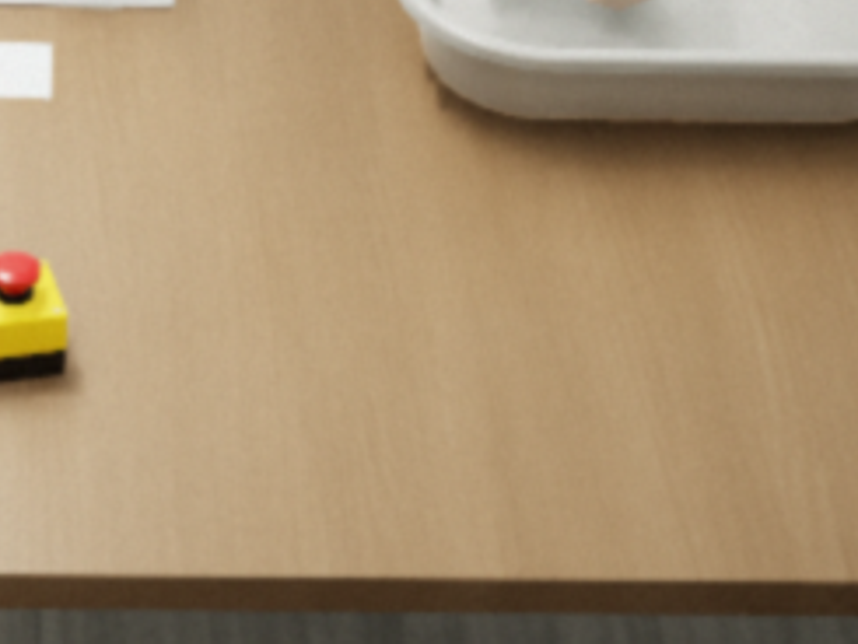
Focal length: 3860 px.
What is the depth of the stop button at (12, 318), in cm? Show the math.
Real size: about 9.7 cm
Edges: (12, 252), (12, 381)
Apparent size = 381 - 252 = 129 px
Distance from the camera = focal length * real size / apparent size = 3860 * 9.7 / 129 = 290.2 cm
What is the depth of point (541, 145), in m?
3.116
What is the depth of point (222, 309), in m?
2.938
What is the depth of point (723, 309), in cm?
295.4
